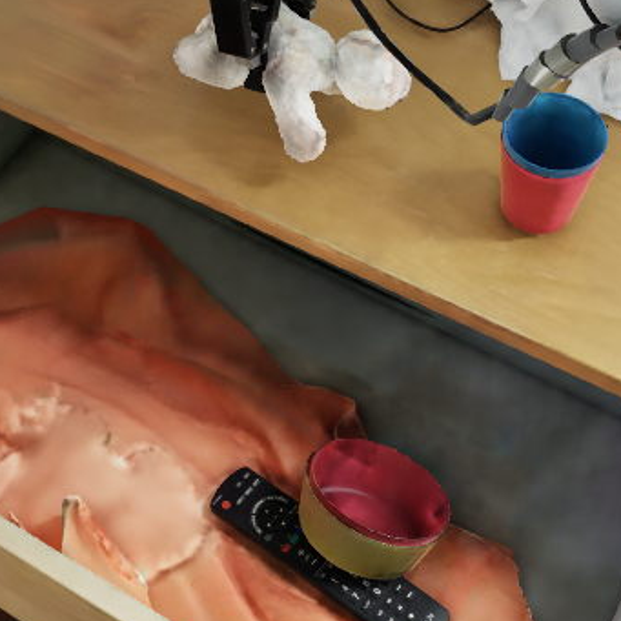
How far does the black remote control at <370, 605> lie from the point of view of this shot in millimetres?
1038
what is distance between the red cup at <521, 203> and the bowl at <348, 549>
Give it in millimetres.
300
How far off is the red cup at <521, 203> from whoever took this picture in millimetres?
966
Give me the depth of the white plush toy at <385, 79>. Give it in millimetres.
952
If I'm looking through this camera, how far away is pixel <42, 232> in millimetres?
1261
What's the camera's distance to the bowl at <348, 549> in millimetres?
1015
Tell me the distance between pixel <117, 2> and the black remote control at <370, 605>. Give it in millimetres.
566
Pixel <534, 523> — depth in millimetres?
1117
